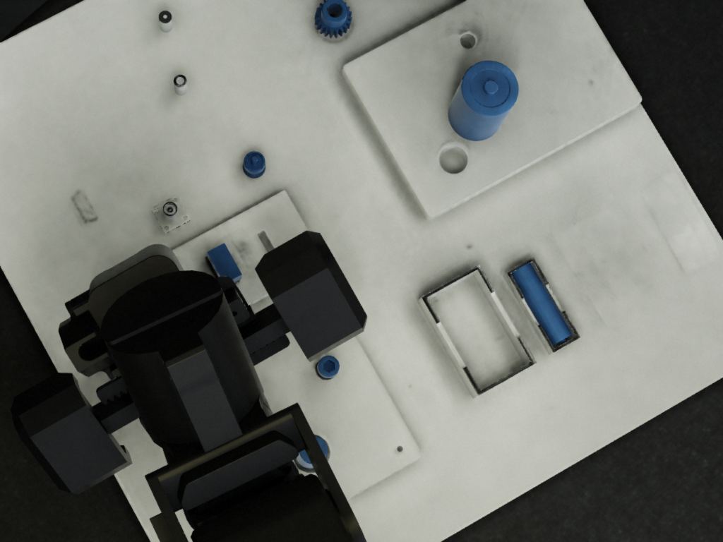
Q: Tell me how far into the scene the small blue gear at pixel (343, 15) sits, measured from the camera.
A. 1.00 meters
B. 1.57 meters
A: A
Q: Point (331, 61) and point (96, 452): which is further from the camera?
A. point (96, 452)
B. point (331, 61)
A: B
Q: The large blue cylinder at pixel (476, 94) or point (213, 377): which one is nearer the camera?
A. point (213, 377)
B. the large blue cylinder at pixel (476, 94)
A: A
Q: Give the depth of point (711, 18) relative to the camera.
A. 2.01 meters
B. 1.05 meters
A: B
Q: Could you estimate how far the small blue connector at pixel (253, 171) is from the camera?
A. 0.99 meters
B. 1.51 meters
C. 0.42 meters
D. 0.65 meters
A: A
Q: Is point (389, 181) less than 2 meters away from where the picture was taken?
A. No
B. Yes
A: B
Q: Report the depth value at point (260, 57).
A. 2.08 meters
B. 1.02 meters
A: B
